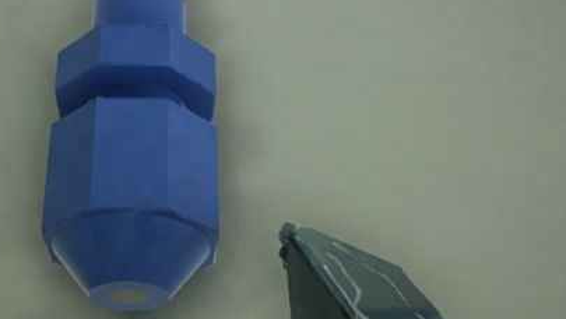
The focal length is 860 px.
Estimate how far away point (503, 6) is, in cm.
14.5
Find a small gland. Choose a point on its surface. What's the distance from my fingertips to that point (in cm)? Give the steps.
Where the fingertips would meet: pixel (106, 234), depth ≈ 10.1 cm
Small gland: pixel (155, 175), depth ≈ 10.3 cm
Forward = object depth - fingertip depth = 10.3 - 10.1 = 0.2 cm
Right of the fingertips ≈ 0.6 cm
Down from the fingertips ≈ -0.7 cm
Distance = sqrt(forward^2 + right^2 + down^2) = sqrt(0.2^2 + 0.6^2 + (-0.7)^2) = 0.9 cm
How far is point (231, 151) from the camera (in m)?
0.131
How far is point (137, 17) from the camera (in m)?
0.120
